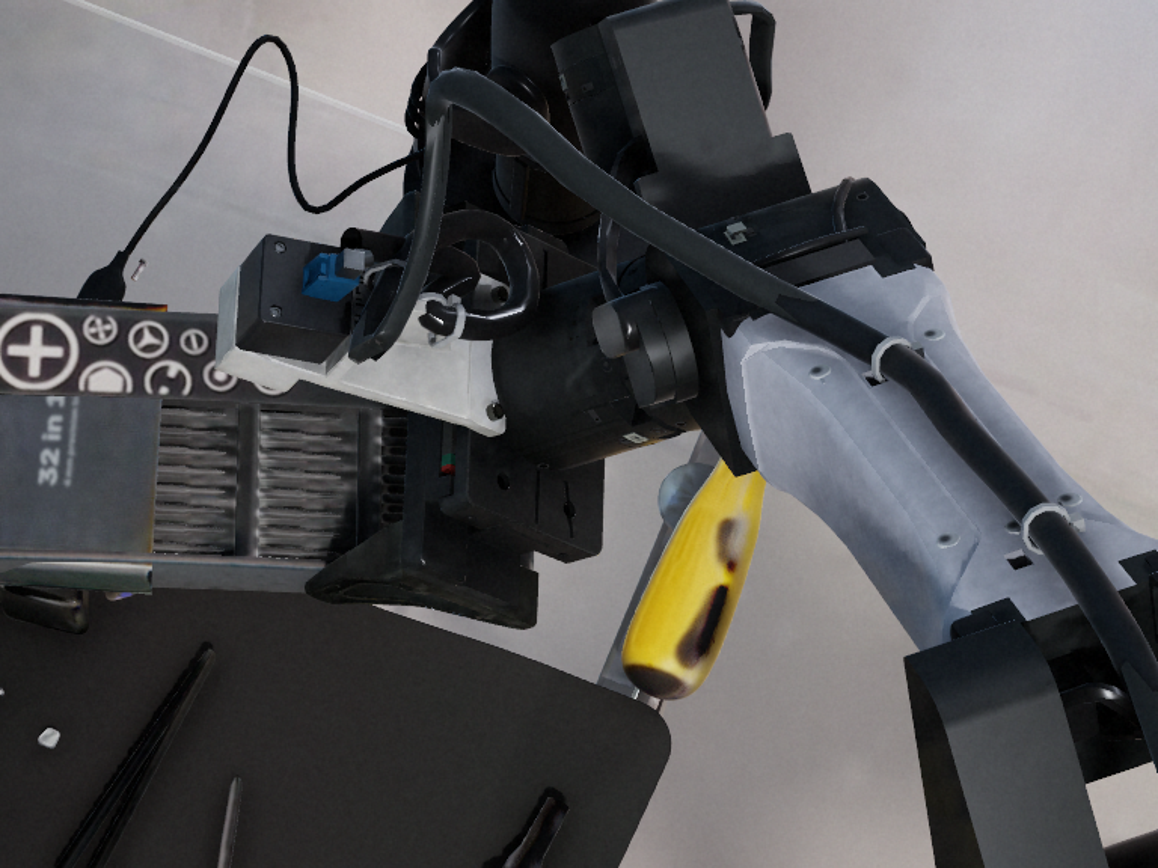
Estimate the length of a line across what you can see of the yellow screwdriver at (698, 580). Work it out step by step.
Physical size ≈ 3.1 cm
Edges: (657, 563), (738, 598)
Apparent size = √((738 − 657)² + (598 − 563)²) = 88 px
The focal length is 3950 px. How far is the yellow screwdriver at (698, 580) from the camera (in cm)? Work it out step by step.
Distance = focal length × physical size / apparent size = 3950 × 3.1 / 88 = 139.1 cm
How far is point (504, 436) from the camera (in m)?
1.246
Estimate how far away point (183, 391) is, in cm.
131.6
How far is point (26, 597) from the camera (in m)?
1.369
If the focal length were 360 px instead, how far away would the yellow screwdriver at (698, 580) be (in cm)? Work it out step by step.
Distance = focal length × physical size / apparent size = 360 × 3.1 / 88 = 12.7 cm
